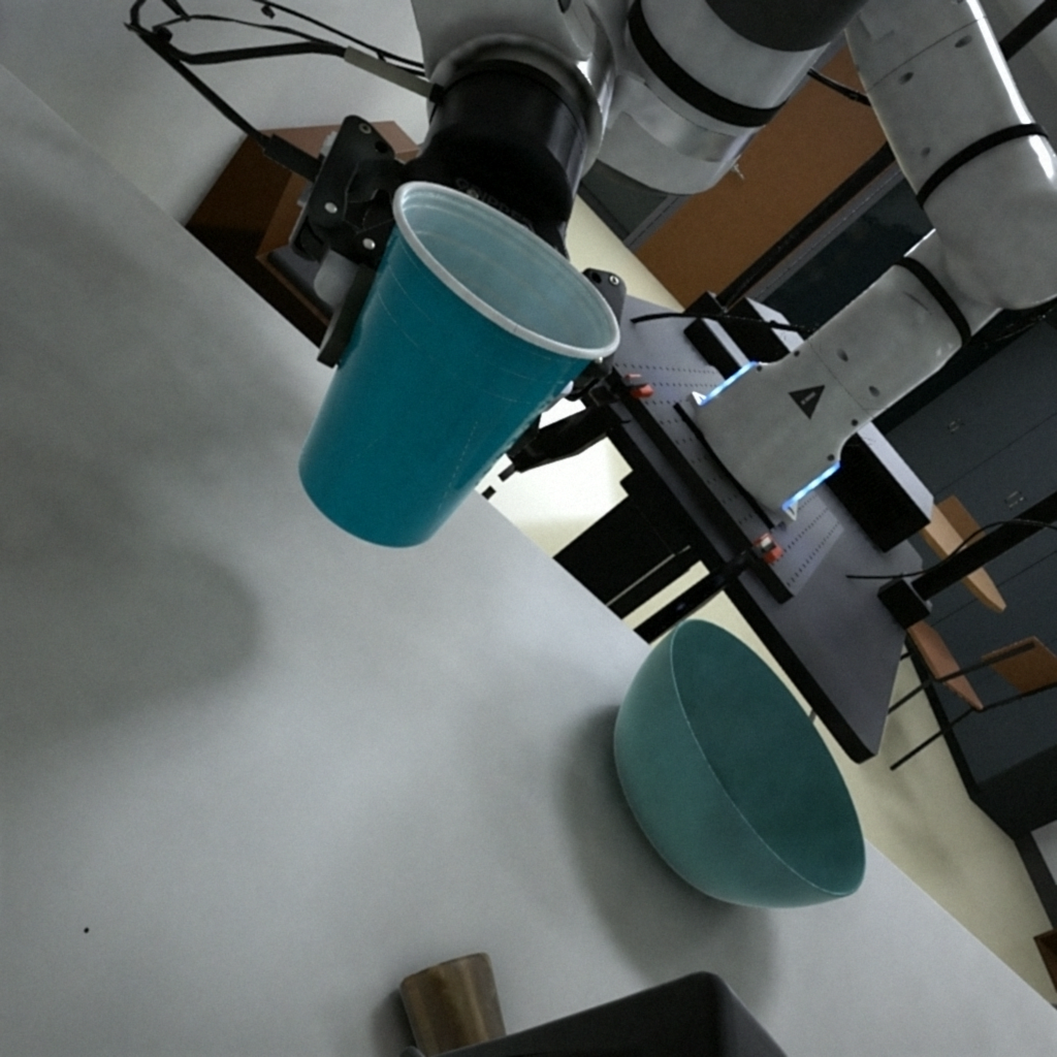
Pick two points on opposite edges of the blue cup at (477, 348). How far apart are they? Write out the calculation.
True size ~ 13.6 cm
Opposite edges: (404, 548), (522, 226)
Apparent size = sqrt((522 - 404)**2 + (548 - 226)**2) = 343 px
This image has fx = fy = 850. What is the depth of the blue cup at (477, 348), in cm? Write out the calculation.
Depth = focal length * true size / apparent size = 850 * 13.6 / 343 = 33.7 cm
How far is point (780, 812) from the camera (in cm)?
53.7
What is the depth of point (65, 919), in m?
0.235
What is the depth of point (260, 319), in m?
0.501
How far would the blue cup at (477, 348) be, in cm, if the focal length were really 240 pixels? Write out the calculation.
Depth = focal length * true size / apparent size = 240 * 13.6 / 343 = 9.5 cm
